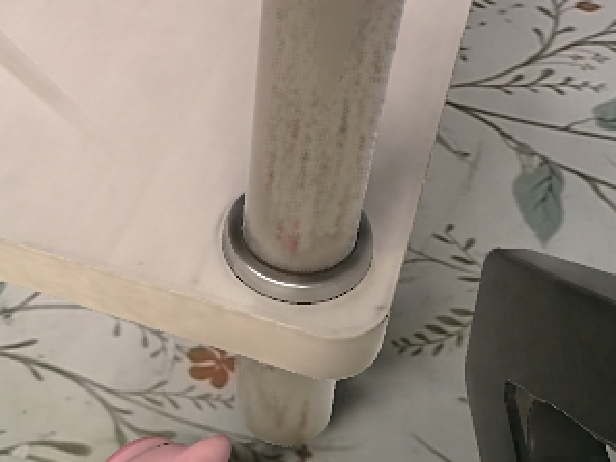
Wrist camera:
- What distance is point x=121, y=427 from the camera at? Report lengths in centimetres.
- Somewhere near 23.6 cm.
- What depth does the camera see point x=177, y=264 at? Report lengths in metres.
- Estimated at 0.188 m.
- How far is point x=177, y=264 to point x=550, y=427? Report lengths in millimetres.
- My estimate is 116 mm.
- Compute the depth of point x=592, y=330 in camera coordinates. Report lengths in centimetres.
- That's 6.6 cm.
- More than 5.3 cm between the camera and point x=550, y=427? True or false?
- True
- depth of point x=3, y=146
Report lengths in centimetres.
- Depth: 20.3 cm.
